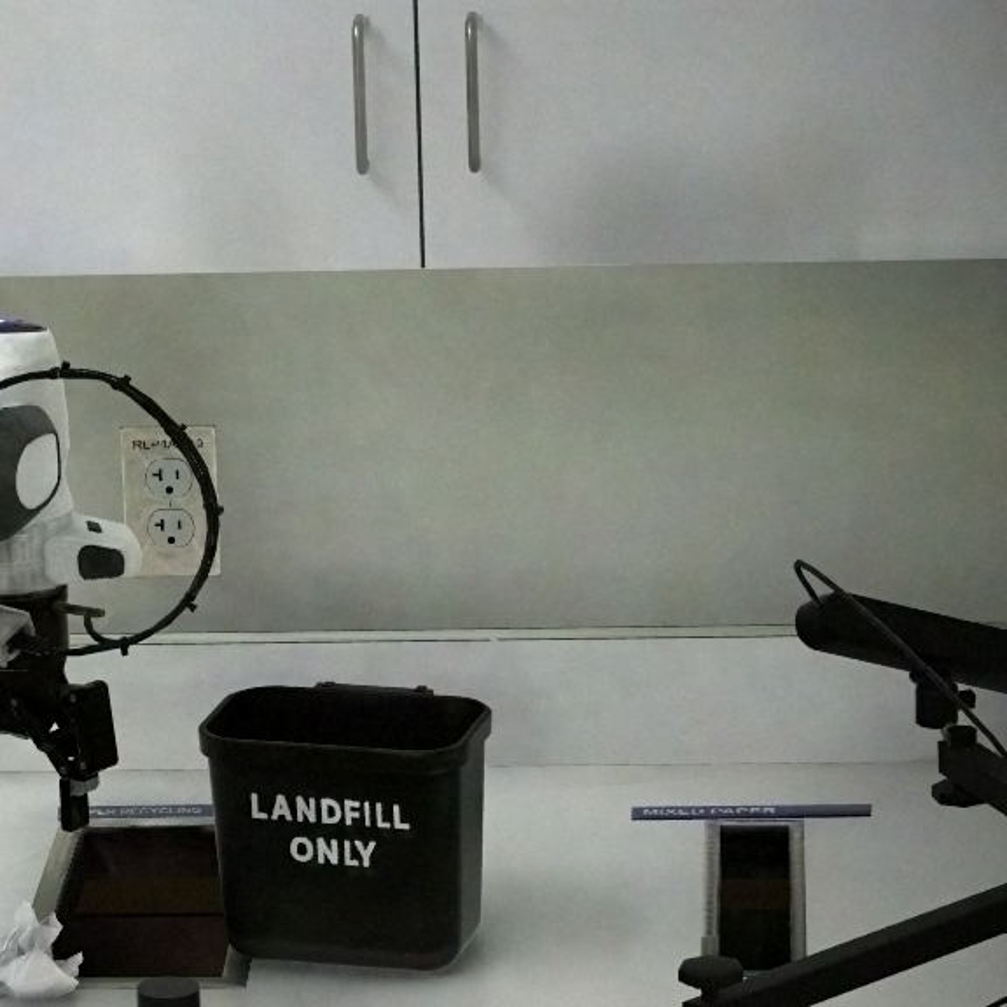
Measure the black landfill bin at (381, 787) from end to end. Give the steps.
Physical size: about 19.9 cm
Endpoints: (330, 964), (347, 683)
Apparent size = sqrt((347 - 330)^2 + (964 - 683)^2) = 282 px
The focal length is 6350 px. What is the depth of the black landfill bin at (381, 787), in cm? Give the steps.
Depth = focal length * physical size / apparent size = 6350 * 19.9 / 282 = 448.1 cm
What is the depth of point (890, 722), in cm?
470.3
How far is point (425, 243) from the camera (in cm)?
433.1
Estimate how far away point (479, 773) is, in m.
4.33
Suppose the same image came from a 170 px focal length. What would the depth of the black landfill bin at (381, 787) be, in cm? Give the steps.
Depth = focal length * physical size / apparent size = 170 * 19.9 / 282 = 12.0 cm
